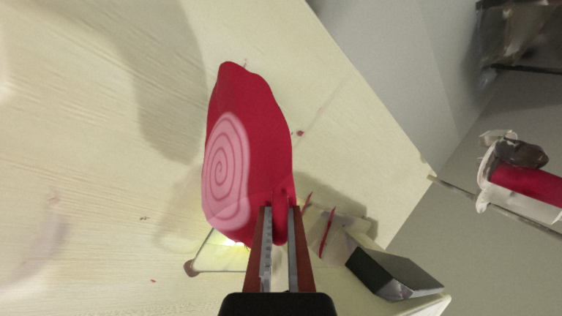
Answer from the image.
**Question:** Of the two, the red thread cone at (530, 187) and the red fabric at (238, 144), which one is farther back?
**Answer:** The red thread cone.

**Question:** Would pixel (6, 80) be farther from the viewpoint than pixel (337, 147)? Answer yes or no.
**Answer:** No.

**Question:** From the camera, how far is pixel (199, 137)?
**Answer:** 10.9 inches.

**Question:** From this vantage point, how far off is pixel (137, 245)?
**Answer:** 11.5 inches.

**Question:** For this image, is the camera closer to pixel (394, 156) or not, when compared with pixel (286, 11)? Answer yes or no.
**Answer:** No.

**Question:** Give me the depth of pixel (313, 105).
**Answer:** 13.8 inches.

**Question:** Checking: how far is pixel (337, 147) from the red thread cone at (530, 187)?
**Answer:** 13.6 inches.

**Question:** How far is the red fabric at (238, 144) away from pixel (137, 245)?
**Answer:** 9.2 inches.

